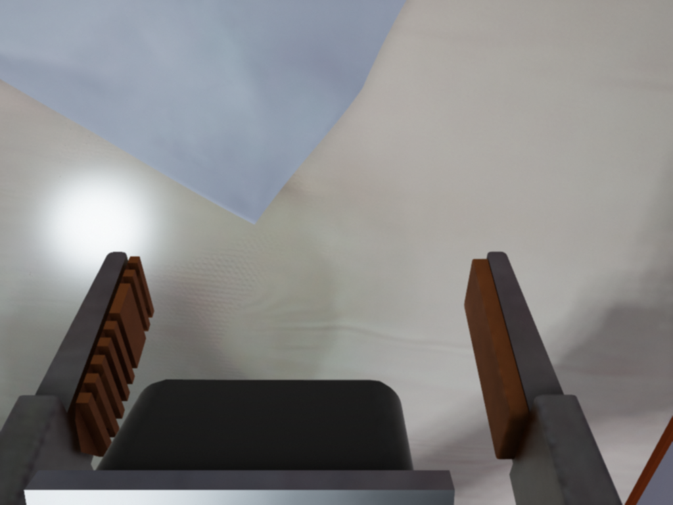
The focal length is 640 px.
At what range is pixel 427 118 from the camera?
36.6 cm

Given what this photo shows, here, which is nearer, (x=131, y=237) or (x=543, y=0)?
(x=543, y=0)

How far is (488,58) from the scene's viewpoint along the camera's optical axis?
0.353 metres

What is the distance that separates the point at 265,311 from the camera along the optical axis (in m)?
0.416

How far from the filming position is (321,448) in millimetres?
47

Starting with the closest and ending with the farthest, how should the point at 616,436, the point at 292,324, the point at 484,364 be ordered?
the point at 484,364, the point at 292,324, the point at 616,436

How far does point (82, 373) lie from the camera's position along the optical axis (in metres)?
0.109

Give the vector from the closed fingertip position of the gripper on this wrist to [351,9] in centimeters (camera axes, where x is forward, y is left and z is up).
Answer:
(20.0, -1.4, 13.4)

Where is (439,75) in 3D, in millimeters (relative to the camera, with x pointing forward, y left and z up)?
(356, -57, 98)

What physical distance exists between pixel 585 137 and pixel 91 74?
0.921 feet

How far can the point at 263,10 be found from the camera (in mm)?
336

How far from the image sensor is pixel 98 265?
1.303ft

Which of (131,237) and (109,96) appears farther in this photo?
(131,237)

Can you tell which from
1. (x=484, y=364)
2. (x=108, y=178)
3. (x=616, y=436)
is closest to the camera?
(x=484, y=364)

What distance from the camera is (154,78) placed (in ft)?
1.143

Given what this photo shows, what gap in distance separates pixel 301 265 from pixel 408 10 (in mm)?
162

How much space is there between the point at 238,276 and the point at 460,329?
151mm

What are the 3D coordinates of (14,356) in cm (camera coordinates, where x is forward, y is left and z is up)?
(42.3, 21.3, -6.8)

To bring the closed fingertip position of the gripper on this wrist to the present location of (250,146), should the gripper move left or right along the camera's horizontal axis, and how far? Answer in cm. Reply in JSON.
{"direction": "left", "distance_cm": 4.3}

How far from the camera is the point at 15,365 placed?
0.426 meters

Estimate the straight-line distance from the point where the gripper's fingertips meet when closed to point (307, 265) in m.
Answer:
0.266

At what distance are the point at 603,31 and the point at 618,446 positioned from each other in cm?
30.2

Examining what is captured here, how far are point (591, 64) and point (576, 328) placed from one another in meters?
0.174

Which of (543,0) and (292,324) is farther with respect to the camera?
(292,324)

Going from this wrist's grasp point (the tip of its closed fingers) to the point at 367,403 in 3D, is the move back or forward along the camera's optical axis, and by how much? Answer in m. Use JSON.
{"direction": "back", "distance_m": 0.084}

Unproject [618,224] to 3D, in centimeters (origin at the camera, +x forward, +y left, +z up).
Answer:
(39.9, -17.6, 1.7)

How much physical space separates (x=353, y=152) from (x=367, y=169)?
0.51 inches
